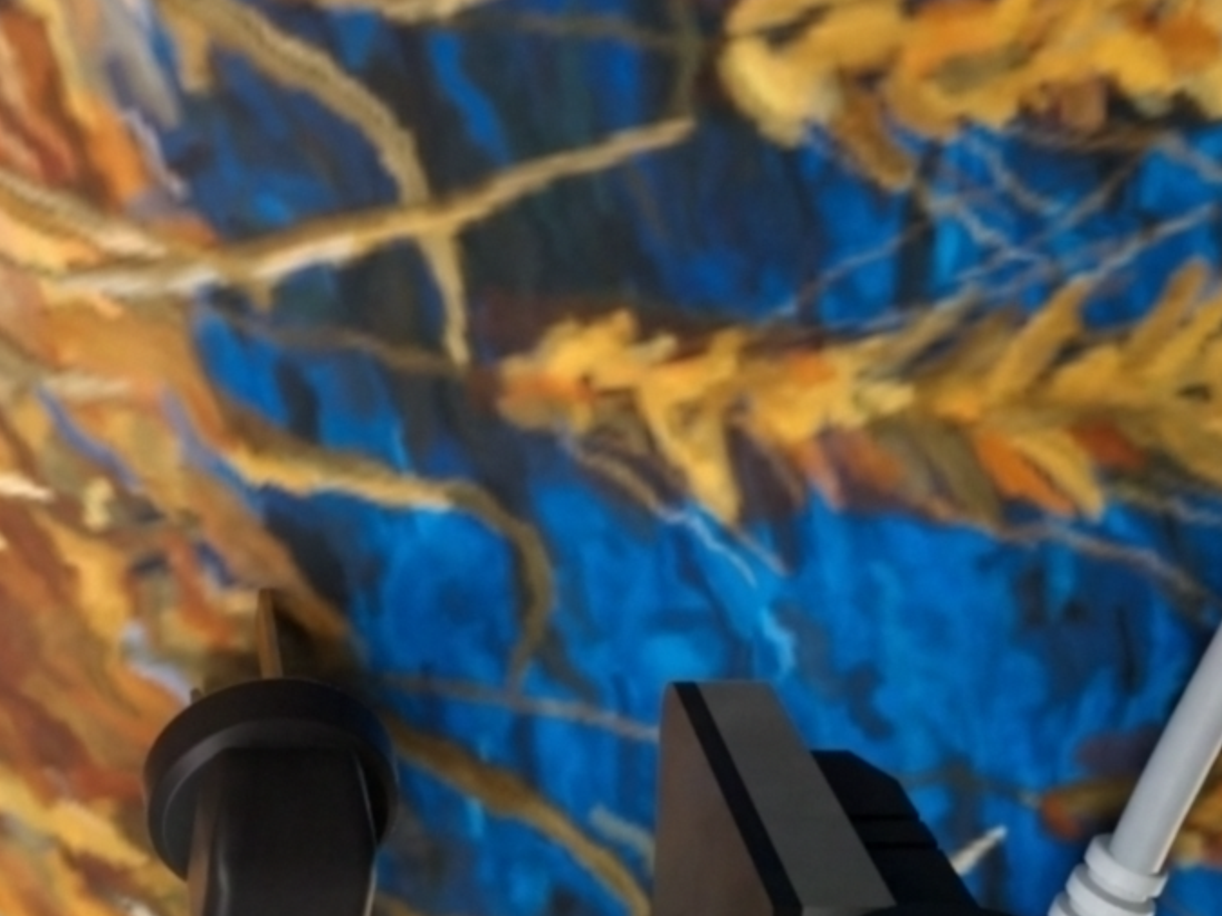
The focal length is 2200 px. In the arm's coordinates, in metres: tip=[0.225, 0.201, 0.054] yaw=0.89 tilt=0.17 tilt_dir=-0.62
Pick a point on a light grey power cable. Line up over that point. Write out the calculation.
Light grey power cable: pixel (1161, 799)
Going straight down, the gripper lands at: (315, 204)
Error right in the image ≈ 0.114 m
Error up in the image ≈ -0.077 m
Image right, in the arm's axes = (cos(yaw), sin(yaw)) = (cos(0.89), sin(0.89)) = (0.629, 0.777)
Image up, in the arm's axes = (-sin(yaw), cos(yaw)) = (-0.777, 0.629)
Move = error right × image right + error up × image up = 0.114 × (0.629, 0.777) + (-0.077) × (-0.777, 0.629) = (0.132, 0.040) m
New position = tip + move = (0.225, 0.201) + (0.132, 0.040) = (0.357, 0.241) m
Distance to move = √(0.132² + 0.040²) = 0.138 m
Lined up to begin with (within 0.02 m)? 0.138 ≥ 0.02, so no
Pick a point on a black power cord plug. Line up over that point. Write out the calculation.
Black power cord plug: pixel (268, 837)
Going straight down, the gripper lands at: (315, 204)
Error right in the image ≈ -0.005 m
Error up in the image ≈ -0.064 m
Image right, in the arm's axes = (cos(yaw), sin(yaw)) = (cos(0.89), sin(0.89)) = (0.629, 0.777)
Image up, in the arm's axes = (-sin(yaw), cos(yaw)) = (-0.777, 0.629)
Move = error right × image right + error up × image up = -0.005 × (0.629, 0.777) + (-0.064) × (-0.777, 0.629) = (0.047, -0.044) m
New position = tip + move = (0.225, 0.201) + (0.047, -0.044) = (0.272, 0.157) m
Distance to move = √(0.047² + (-0.044)²) = 0.064 m
Lined up to begin with (within 0.02 m)? 0.064 ≥ 0.02, so no
